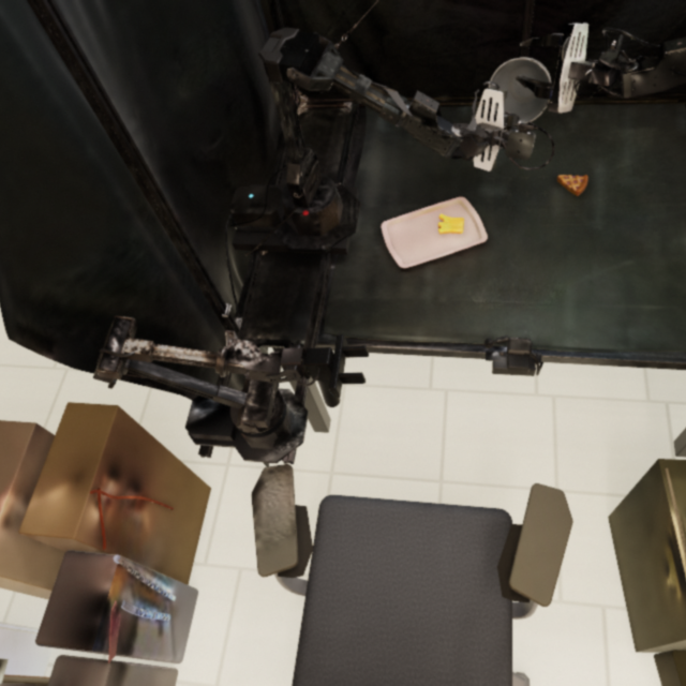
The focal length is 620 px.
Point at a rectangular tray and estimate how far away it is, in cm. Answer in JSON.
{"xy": [414, 235], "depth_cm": 143.9}
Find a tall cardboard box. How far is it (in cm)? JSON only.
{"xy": [134, 501], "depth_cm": 151.9}
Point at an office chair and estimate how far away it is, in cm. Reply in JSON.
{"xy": [450, 608], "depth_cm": 133.6}
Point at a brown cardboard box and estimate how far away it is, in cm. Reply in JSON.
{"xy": [16, 449], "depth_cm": 133.6}
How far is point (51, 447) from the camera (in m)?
1.394
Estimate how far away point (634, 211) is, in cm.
140.7
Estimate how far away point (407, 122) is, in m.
1.099
